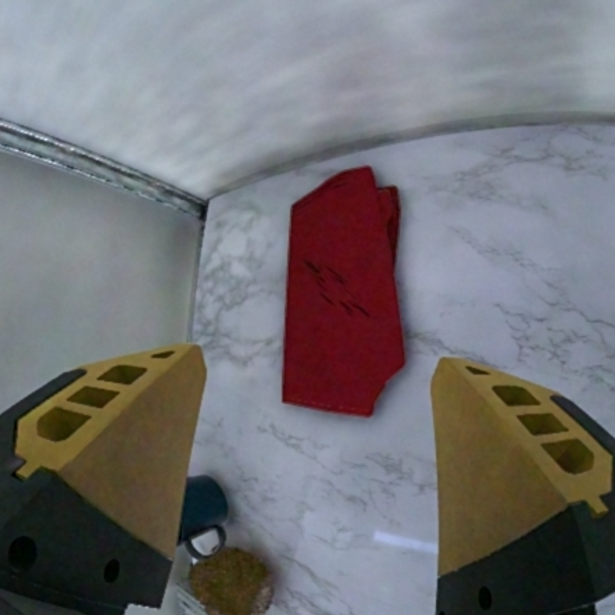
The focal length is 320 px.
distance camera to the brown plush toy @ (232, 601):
0.245 metres
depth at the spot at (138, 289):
0.446 metres
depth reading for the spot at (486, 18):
0.144 metres
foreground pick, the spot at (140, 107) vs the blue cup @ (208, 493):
the spot at (140, 107)
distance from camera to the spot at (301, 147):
0.365 metres
